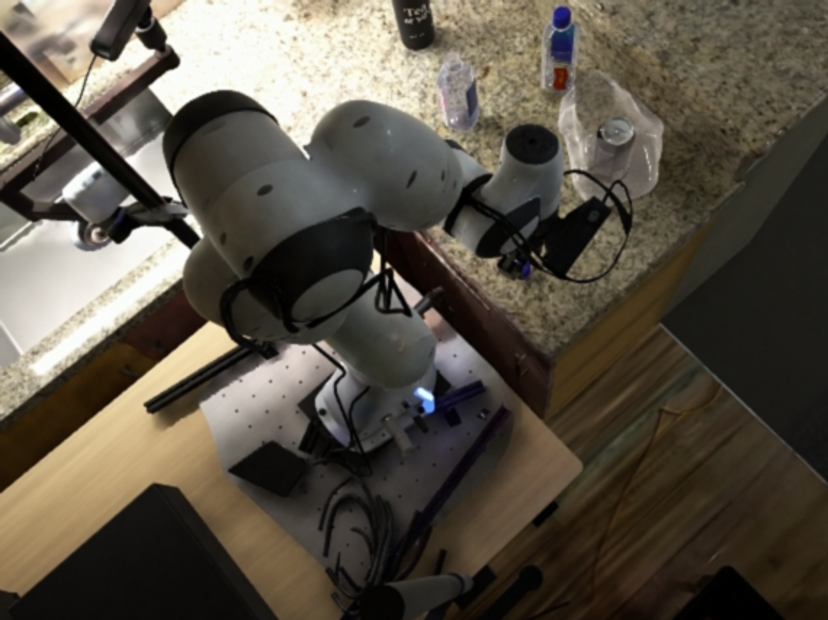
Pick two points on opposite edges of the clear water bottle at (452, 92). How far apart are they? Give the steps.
True size ≈ 6.8 cm
Edge pixels: (438, 94), (476, 89)
Apparent size = √((476 - 438)² + (94 - 89)²) = 38 px
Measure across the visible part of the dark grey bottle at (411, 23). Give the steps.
True size ≈ 6.8 cm
Edge pixels: (398, 26), (432, 19)
Apparent size = √((432 - 398)² + (26 - 19)²) = 35 px
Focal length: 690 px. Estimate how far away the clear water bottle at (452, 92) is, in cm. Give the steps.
Depth = focal length × true size / apparent size = 690 × 6.8 / 38 = 123.5 cm
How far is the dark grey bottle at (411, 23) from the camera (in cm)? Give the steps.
Depth = focal length × true size / apparent size = 690 × 6.8 / 35 = 134.1 cm
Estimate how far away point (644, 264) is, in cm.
123.3
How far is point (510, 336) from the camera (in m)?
1.509
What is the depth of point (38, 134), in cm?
143.0
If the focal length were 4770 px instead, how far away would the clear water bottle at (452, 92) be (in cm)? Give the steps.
Depth = focal length × true size / apparent size = 4770 × 6.8 / 38 = 853.6 cm
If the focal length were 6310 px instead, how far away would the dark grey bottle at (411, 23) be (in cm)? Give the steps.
Depth = focal length × true size / apparent size = 6310 × 6.8 / 35 = 1225.9 cm
